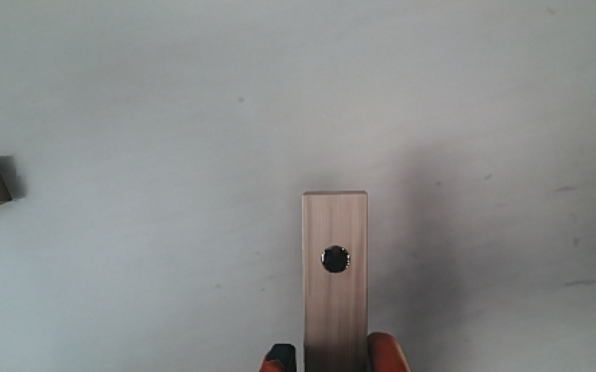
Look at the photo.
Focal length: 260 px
**Question:** Checking: how far is pixel (114, 336) from my camera right now? (in cm)
**Answer:** 12.6 centimetres.

**Question:** how far is pixel (446, 148) from pixel (62, 266) in real life
(in cm)
**Answer:** 16.5 centimetres.

**Question:** Quick one: depth of pixel (349, 145)? (in cm)
**Answer:** 10.4 centimetres.

